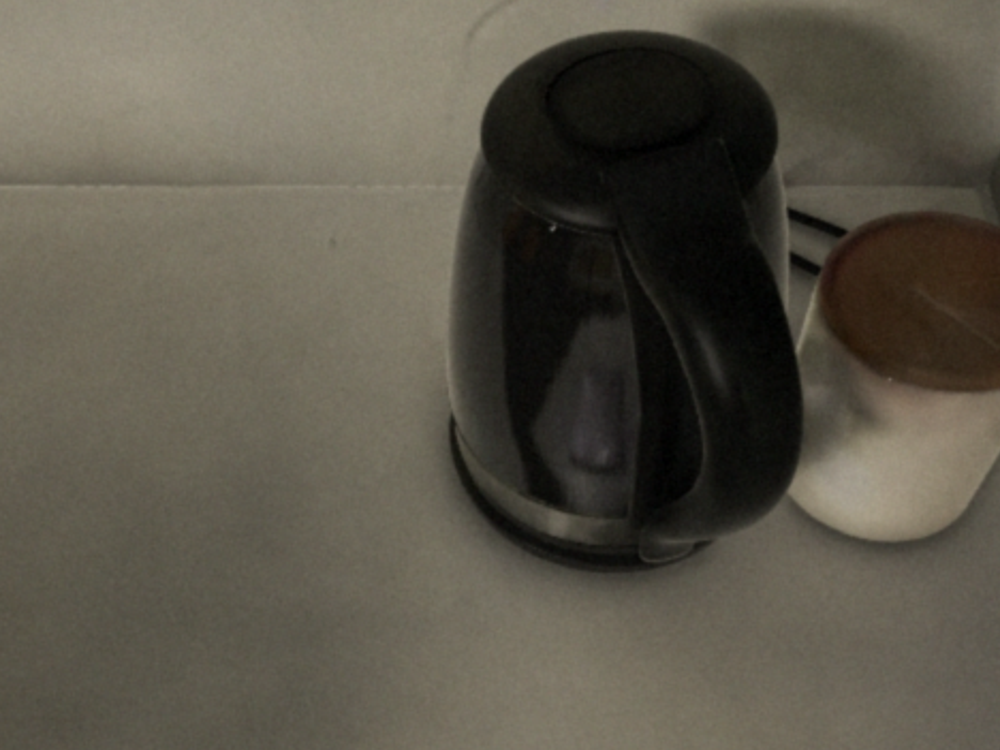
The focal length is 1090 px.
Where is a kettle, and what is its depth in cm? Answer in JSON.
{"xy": [614, 402], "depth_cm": 45.0}
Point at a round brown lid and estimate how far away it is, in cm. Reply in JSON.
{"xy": [898, 274], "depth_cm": 47.0}
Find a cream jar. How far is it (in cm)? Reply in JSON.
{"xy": [860, 415], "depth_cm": 47.7}
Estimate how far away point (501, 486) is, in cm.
53.7
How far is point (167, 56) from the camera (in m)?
0.686
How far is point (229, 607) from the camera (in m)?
0.571
